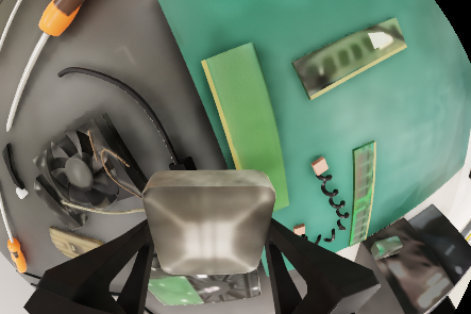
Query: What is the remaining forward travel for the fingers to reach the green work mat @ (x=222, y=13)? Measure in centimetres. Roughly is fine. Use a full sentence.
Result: The forward offset of the green work mat @ (x=222, y=13) from the gripper's fingertips along the approach axis is 4 cm.
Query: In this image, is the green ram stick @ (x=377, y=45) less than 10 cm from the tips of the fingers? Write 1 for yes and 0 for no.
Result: 0
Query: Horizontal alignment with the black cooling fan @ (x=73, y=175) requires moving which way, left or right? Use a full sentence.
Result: The side of the gripper that the black cooling fan @ (x=73, y=175) is on is the left.
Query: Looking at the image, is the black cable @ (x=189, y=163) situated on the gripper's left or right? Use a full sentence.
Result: Horizontally, the black cable @ (x=189, y=163) is offset from the gripper to the left.
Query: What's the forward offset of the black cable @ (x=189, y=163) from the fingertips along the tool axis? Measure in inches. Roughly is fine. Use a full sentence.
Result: The approach-axis offset between the TCP and the black cable @ (x=189, y=163) is 2 in.
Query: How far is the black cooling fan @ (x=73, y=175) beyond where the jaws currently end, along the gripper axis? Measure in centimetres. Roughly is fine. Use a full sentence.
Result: The axial distance from the jaws to the black cooling fan @ (x=73, y=175) is 4 cm.
